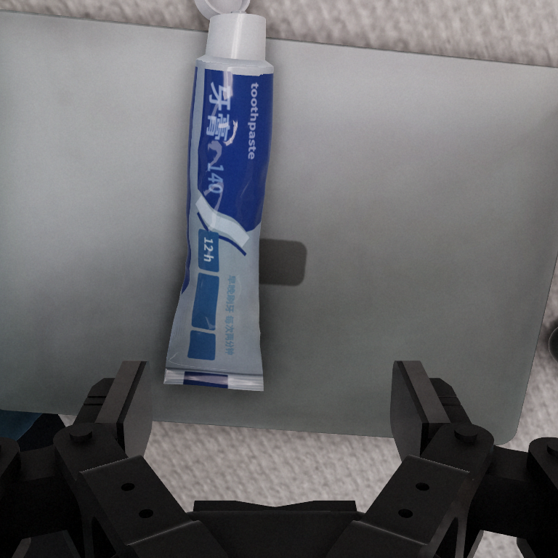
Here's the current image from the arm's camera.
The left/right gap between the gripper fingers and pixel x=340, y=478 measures 2 in right.
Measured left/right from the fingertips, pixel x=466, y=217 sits 4 in right.
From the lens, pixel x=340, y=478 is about 17 in away.
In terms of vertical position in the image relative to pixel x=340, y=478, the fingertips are further up.
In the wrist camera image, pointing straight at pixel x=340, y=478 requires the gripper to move down.
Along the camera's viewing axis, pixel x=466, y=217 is 15 in out.
